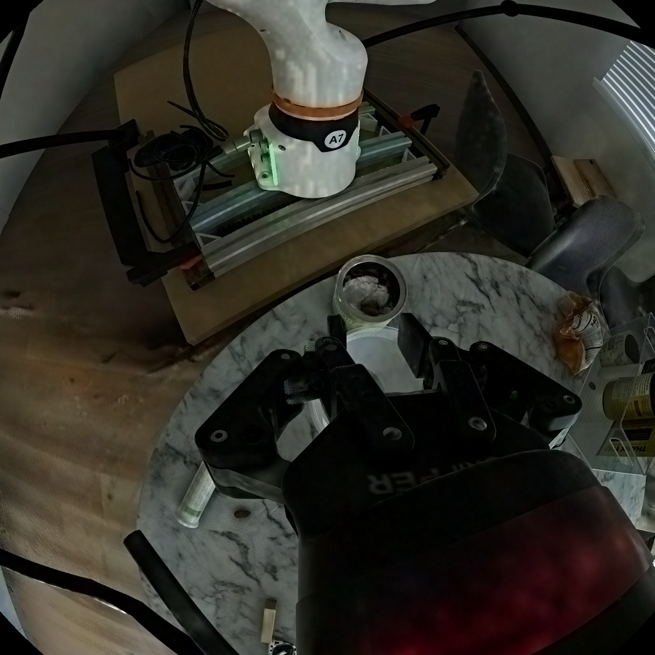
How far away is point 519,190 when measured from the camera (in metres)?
0.864

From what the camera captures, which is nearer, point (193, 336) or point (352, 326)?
point (352, 326)

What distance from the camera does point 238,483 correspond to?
0.077 m

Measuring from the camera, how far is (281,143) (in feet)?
1.114

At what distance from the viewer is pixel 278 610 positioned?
11.05 inches

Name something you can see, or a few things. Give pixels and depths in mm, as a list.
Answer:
- small wooden furniture (568,168): 1191 mm
- white tube (203,483): 300 mm
- chair (477,154): 592 mm

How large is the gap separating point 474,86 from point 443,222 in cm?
84.5

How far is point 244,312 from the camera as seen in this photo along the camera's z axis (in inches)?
16.89

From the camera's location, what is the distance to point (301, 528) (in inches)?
2.21

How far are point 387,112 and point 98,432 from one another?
4.976ft

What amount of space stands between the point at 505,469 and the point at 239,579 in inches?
17.08

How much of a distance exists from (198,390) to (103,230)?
1460mm

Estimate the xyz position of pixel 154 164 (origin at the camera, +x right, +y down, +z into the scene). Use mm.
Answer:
(-298, -281, 402)

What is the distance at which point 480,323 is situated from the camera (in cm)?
40.7

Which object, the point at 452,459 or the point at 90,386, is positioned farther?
the point at 90,386

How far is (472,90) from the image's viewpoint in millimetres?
552

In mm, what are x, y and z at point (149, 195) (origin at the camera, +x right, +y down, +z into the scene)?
(-339, -252, 461)

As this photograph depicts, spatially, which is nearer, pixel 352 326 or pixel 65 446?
pixel 352 326
